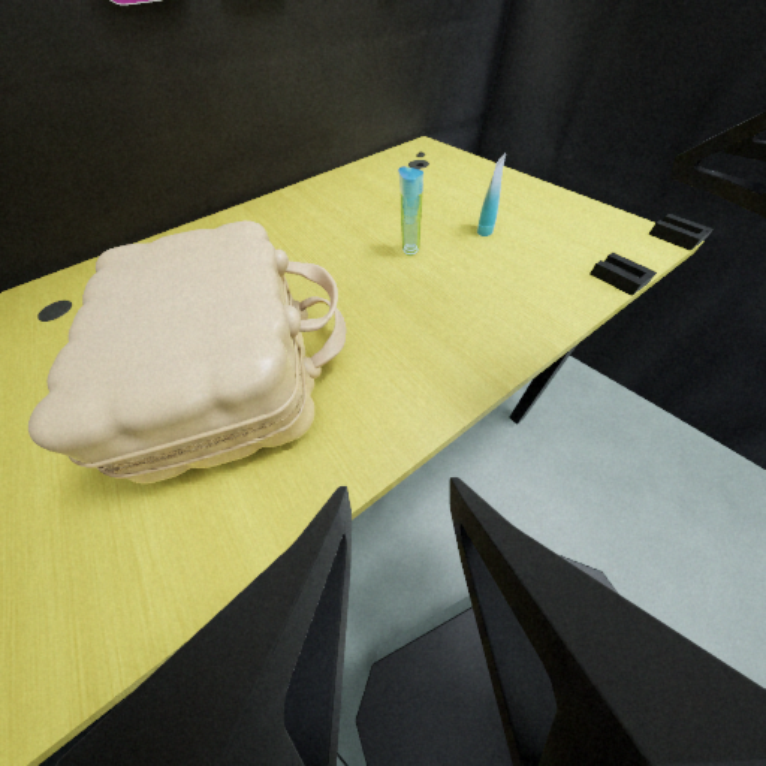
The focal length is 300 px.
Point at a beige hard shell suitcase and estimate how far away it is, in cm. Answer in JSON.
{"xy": [178, 322], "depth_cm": 29.9}
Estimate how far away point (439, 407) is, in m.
0.389
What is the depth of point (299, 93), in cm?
63.4
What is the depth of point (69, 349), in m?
0.287
